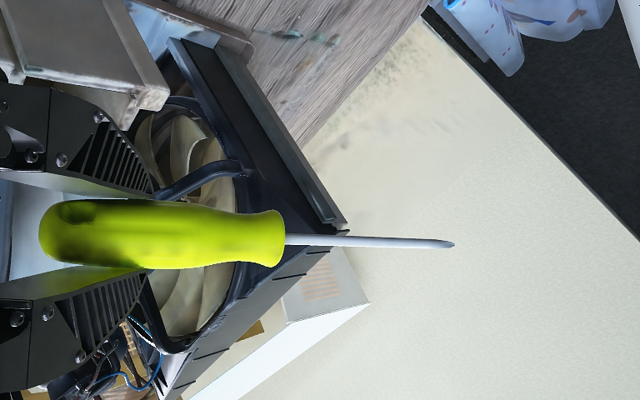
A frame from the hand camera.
Is distance camera to the white metal casing located at (326, 287) smaller than 1000 millimeters? Write 1 for yes and 0 for no.
1
Is it the yellow-green screwdriver located at (214, 230) or the surface at (230, 326) that's closer to the camera?
yellow-green screwdriver located at (214, 230)
The surface at (23, 287) — depth? (in mm)
130
